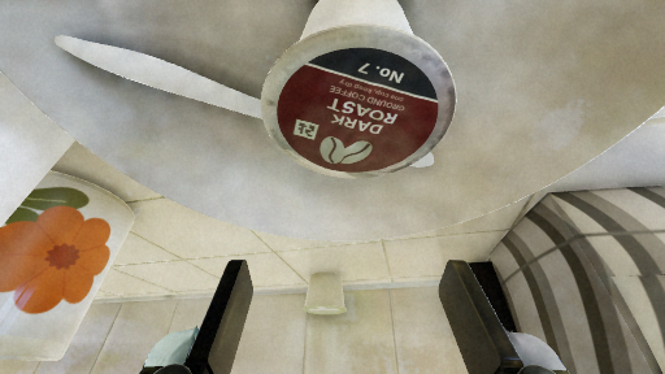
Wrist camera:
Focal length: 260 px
the white knife @ (181, 81) depth (from camera) (inches) = 3.7
farther target (the surface at (570, 104), the small white cup @ (399, 112)) = surface at (570, 104)
estimated depth of the surface at (111, 234) (inches) = 7.2
straight-line distance the small white cup @ (399, 112) to the white knife @ (181, 81) (inches) = 3.1
